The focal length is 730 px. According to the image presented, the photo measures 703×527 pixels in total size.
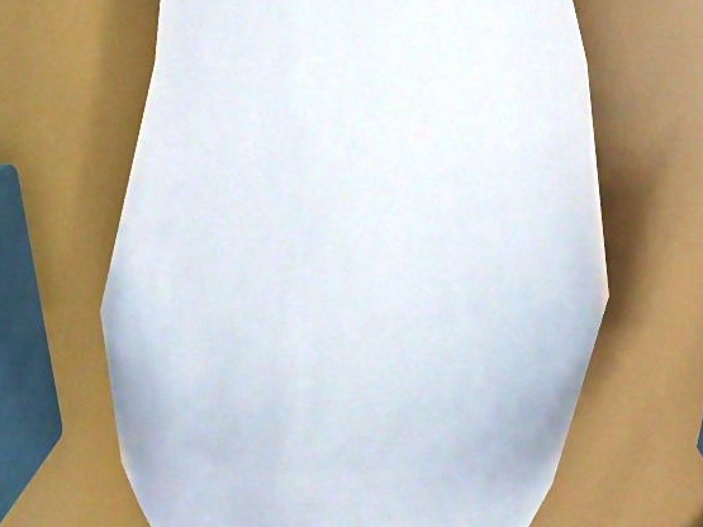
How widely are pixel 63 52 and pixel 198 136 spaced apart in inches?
1.52

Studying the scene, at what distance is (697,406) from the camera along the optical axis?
3.67 inches

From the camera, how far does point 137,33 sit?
0.076 m

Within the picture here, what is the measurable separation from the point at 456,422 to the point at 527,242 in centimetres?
1.4

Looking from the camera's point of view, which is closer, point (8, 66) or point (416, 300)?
point (416, 300)

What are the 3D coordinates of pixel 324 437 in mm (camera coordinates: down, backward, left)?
(12, -52, 2)

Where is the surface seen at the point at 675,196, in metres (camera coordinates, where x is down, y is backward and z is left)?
(-0.007, -0.080, -0.036)

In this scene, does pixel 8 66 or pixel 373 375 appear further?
pixel 8 66

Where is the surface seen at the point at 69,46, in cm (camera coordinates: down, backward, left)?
(-2.3, -7.7, 2.9)

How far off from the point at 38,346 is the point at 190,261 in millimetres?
29

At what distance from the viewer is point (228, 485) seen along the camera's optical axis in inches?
2.16

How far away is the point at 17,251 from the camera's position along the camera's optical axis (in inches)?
2.58

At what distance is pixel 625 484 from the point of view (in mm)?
100

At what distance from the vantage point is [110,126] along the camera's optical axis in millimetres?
81

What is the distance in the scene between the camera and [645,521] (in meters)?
0.103

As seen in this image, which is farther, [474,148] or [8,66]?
[8,66]

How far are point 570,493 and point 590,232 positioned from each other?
60mm

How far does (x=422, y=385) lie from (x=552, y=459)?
1.8 cm

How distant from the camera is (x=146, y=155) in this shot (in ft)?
0.172

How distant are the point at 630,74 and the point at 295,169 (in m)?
0.045

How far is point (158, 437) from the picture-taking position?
56 millimetres
